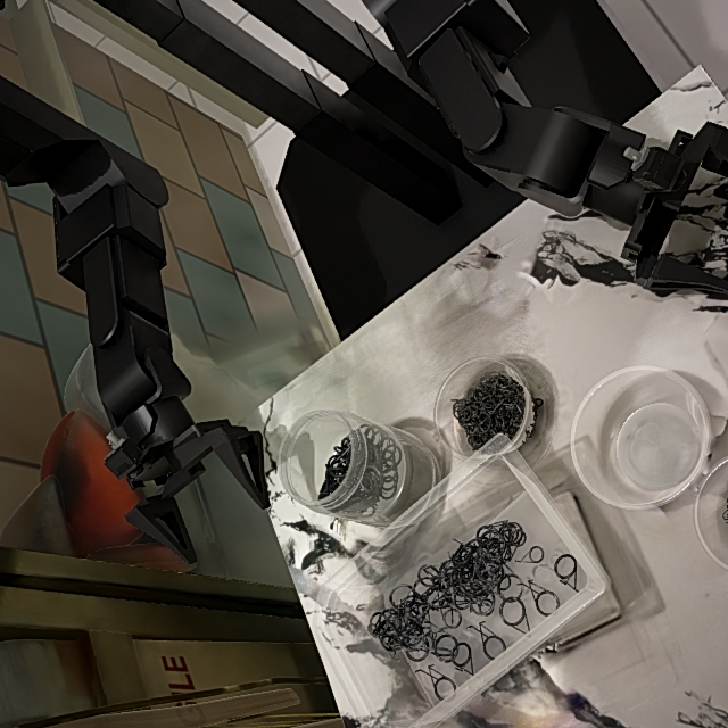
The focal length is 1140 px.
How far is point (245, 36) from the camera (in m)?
1.39
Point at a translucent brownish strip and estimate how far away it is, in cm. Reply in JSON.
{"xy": [158, 718], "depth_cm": 103.4}
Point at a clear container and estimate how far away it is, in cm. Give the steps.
Location: (365, 477)
Edge pixels: (280, 444), (402, 485)
Apparent size = √((402 − 280)² + (485 − 444)²) = 129 px
Physical size ≈ 11.5 cm
Distance from the camera = focal length × physical size / apparent size = 1140 × 11.5 / 129 = 101.6 cm
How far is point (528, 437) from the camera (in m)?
1.04
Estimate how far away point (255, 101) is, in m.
1.41
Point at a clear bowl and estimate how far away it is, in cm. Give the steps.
Location: (622, 436)
Edge pixels: (640, 365), (640, 509)
Apparent size = 509 − 365 = 144 px
Physical size ≈ 12.0 cm
Distance from the camera = focal length × physical size / apparent size = 1140 × 12.0 / 144 = 95.0 cm
